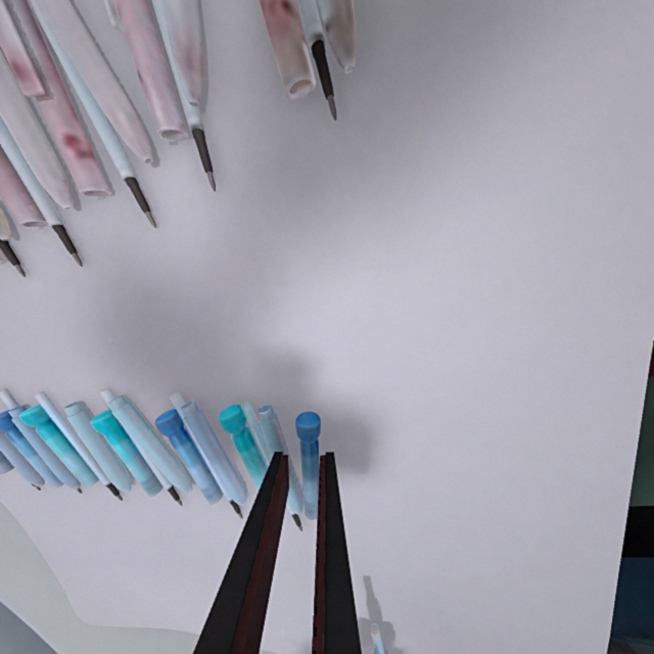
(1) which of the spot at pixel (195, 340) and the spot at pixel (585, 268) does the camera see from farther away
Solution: spot at pixel (195, 340)
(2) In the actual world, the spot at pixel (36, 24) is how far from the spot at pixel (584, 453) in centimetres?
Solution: 28.9
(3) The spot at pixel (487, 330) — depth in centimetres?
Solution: 10.0
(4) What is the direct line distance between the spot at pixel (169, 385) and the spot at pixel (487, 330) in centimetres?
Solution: 17.6
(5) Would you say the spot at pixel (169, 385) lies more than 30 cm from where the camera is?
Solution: no
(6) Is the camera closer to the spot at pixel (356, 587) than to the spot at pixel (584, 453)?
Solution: no
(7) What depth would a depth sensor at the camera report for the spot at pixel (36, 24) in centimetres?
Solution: 8.9
